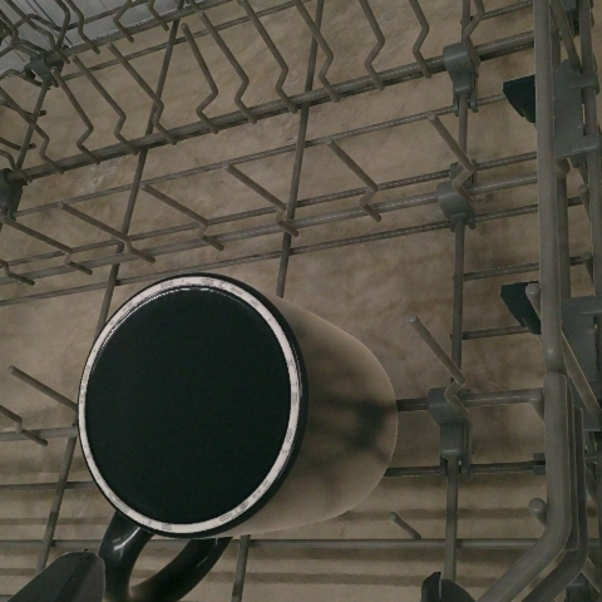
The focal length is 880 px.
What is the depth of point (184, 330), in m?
0.279
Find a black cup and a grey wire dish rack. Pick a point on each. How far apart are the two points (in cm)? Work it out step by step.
Black cup: pixel (231, 433), depth ~ 26.5 cm
Grey wire dish rack: pixel (565, 344), depth ~ 23.8 cm
Difference across the image ~ 9.5 cm
Depth difference = 26.5 - 23.8 = 2.7 cm
Total distance = sqrt(difference across the image**2 + depth difference**2) = sqrt(9.5**2 + 2.7**2) = 9.9 cm
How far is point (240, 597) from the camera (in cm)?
35.2
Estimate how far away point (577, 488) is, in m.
0.209
